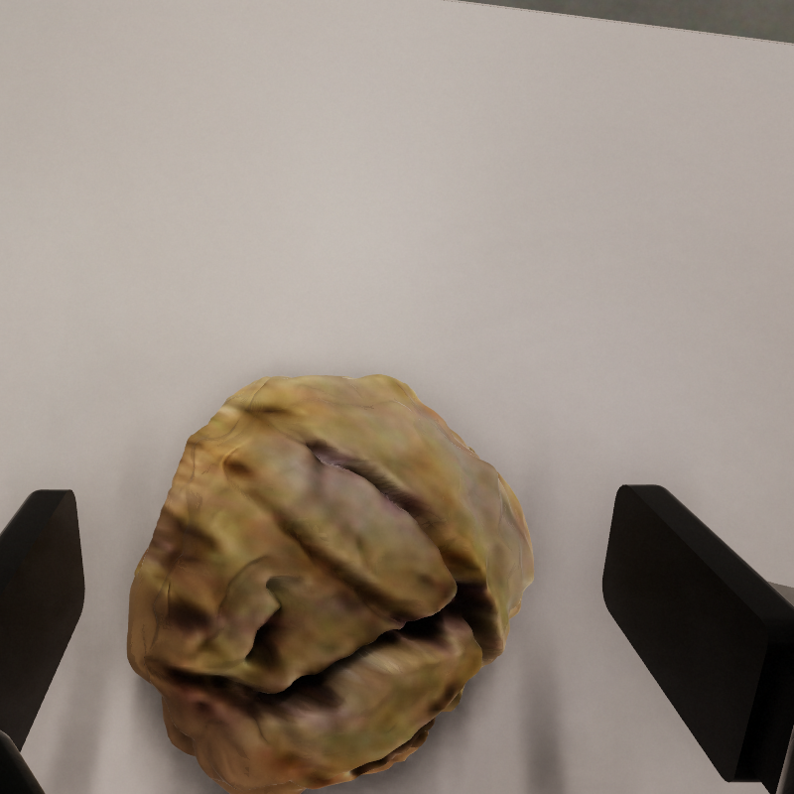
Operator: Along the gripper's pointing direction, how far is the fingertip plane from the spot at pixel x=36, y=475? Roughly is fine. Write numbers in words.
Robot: Four centimetres
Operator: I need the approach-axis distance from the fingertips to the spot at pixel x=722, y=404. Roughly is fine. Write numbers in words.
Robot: Five centimetres
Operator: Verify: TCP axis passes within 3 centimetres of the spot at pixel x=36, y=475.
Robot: No
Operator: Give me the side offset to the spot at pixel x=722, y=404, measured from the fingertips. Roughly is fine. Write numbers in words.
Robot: Right: ten centimetres
